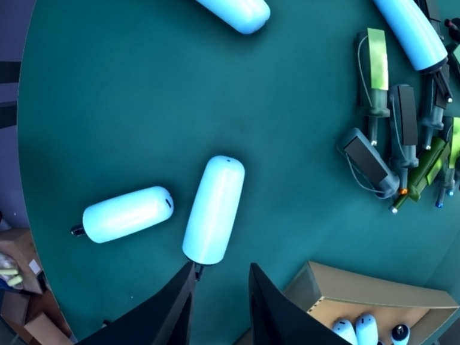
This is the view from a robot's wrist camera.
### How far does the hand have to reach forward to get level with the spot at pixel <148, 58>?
0.111 m from the fingertips.

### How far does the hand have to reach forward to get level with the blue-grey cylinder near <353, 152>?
0.077 m from the fingertips.

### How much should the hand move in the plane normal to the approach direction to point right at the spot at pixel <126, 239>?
The in-plane displacement from the gripper axis to the spot at pixel <126, 239> amounts to 0.114 m left and 0.069 m down.

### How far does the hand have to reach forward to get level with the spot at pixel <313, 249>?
0.099 m from the fingertips.

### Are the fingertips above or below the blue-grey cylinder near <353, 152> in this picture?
In the picture, the fingertips are below the blue-grey cylinder near <353, 152>.

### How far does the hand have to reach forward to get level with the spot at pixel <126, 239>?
0.109 m from the fingertips.

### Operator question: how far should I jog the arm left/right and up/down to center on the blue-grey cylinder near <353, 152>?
Move the gripper 0.104 m right and 0.041 m up.

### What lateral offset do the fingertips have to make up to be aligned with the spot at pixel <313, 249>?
Looks like 0.096 m right.

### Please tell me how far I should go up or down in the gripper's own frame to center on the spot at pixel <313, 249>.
The gripper's vertical error to the spot at pixel <313, 249>, expressed in its own frame, is 0.074 m down.

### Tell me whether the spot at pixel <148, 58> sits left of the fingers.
yes

